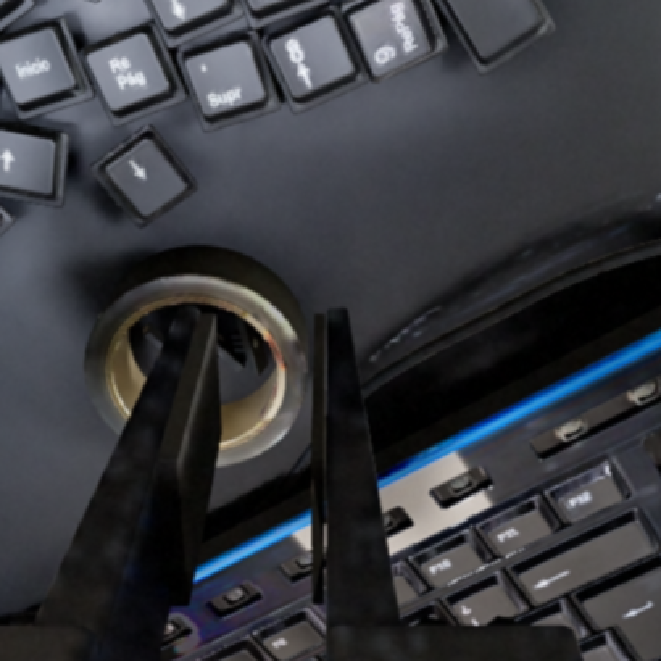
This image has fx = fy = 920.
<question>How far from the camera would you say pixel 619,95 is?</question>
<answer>Roughly 20.2 cm.</answer>
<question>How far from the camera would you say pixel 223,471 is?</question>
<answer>Roughly 24.8 cm.</answer>
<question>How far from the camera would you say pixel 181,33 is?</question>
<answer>Roughly 18.9 cm.</answer>
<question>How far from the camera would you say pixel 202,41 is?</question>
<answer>Roughly 19.7 cm.</answer>
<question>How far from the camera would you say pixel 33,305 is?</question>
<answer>Roughly 22.5 cm.</answer>
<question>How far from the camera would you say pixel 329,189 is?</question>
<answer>Roughly 21.2 cm.</answer>
